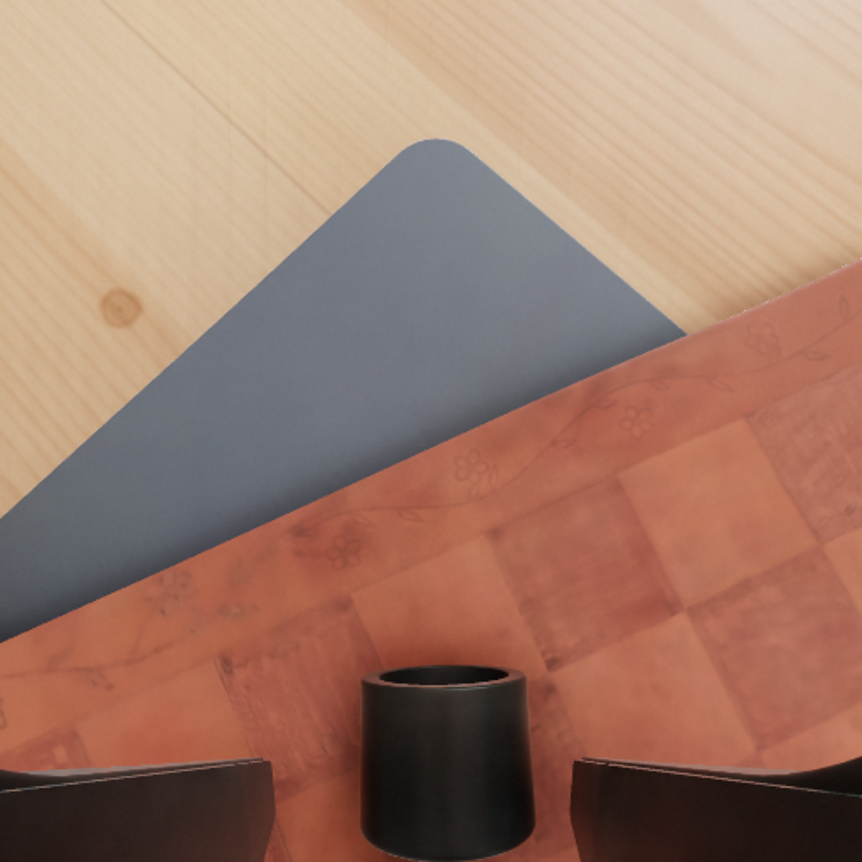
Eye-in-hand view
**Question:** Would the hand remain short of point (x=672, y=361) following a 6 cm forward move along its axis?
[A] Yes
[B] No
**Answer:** B

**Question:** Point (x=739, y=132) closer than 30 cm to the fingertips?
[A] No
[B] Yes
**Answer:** B

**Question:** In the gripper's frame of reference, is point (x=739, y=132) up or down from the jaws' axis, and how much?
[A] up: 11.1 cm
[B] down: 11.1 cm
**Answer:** A

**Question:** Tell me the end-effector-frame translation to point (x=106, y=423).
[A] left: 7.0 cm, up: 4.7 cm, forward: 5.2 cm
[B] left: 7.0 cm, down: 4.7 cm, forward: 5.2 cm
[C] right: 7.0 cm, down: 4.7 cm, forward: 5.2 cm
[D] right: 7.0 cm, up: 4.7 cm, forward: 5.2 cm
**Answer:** A

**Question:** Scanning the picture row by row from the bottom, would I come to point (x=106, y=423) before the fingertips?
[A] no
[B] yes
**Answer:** A

